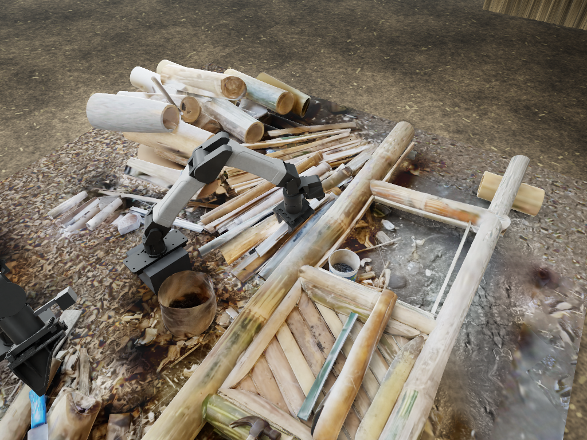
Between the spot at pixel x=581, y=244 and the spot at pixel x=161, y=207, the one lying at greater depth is the spot at pixel x=581, y=244.
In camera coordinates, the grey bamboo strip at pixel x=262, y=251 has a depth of 4.8 ft.
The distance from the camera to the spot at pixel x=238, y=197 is 5.3 ft.
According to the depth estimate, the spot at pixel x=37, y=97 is 7.5 ft from the camera.
